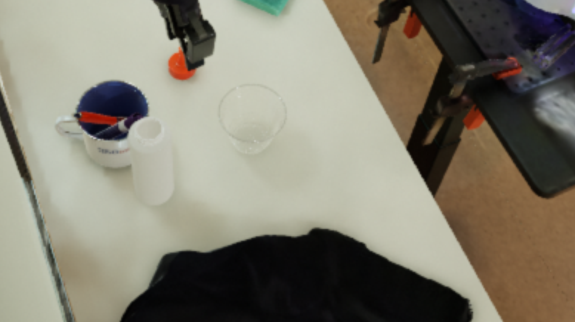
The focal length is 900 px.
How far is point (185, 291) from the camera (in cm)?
109.9
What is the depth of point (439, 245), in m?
1.250
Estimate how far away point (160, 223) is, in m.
1.224
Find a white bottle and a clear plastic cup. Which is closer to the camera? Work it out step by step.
White bottle: pixel (148, 142), depth ≈ 110.8 cm
Clear plastic cup: pixel (246, 115), depth ≈ 131.9 cm
Compare the depths: 110.8 < 131.9
Answer: white bottle
